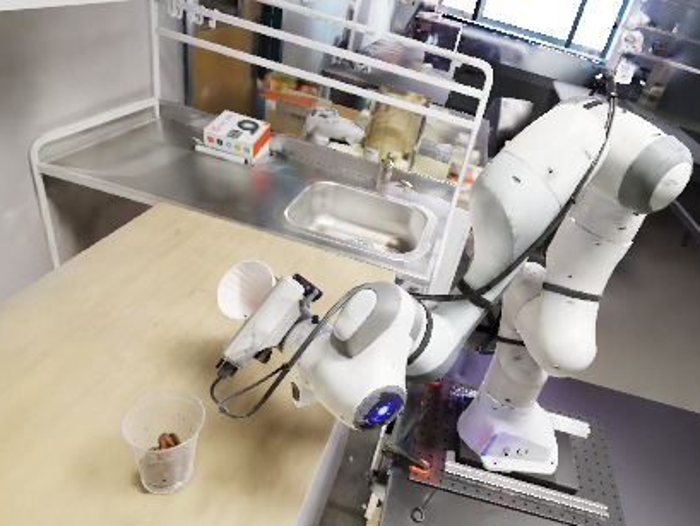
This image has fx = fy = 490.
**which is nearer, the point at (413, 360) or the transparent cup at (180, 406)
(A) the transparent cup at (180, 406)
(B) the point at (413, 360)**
(B) the point at (413, 360)

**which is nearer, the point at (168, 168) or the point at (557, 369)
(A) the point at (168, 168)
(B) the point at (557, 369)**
(B) the point at (557, 369)

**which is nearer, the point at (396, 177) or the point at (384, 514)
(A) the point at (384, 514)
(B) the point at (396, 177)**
(A) the point at (384, 514)

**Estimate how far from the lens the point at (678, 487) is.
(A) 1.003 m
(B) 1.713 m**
(A) 1.003 m

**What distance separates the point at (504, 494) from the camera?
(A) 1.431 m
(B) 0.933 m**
(B) 0.933 m

